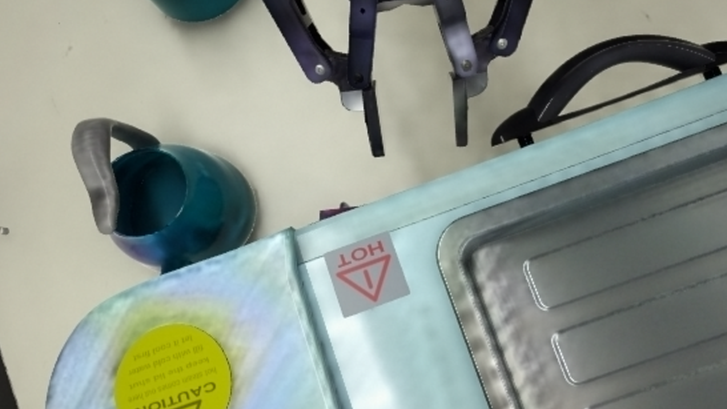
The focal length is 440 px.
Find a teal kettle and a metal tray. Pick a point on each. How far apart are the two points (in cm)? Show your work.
Teal kettle: pixel (204, 196), depth ≈ 35.9 cm
Metal tray: pixel (665, 325), depth ≈ 19.6 cm
Difference across the image ≈ 28.6 cm
Depth difference = 35.9 - 19.6 = 16.3 cm
Straight-line distance = sqrt(difference across the image^2 + depth difference^2) = sqrt(28.6^2 + 16.3^2) = 32.9 cm
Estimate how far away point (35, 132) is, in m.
0.44
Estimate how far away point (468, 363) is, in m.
0.19
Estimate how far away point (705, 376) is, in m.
0.19
